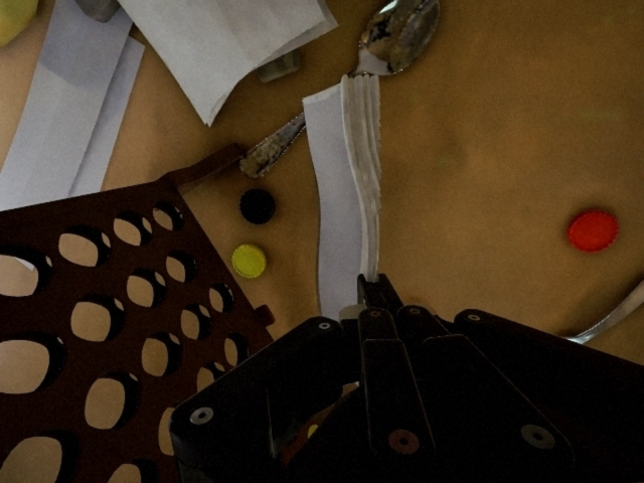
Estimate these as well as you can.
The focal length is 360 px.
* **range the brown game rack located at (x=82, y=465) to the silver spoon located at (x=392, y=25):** 302 millimetres
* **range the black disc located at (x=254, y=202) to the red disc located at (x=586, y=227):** 261 millimetres
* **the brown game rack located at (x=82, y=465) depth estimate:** 140 millimetres
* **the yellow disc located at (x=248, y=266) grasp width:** 32 millimetres
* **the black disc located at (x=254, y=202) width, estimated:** 33 millimetres
